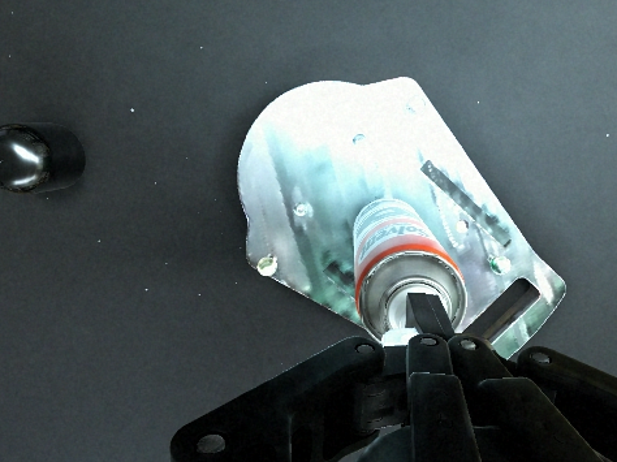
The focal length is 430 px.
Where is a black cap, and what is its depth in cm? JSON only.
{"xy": [33, 171], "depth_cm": 29.9}
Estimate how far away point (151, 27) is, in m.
0.325
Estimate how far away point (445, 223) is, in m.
0.334
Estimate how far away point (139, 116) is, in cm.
33.8
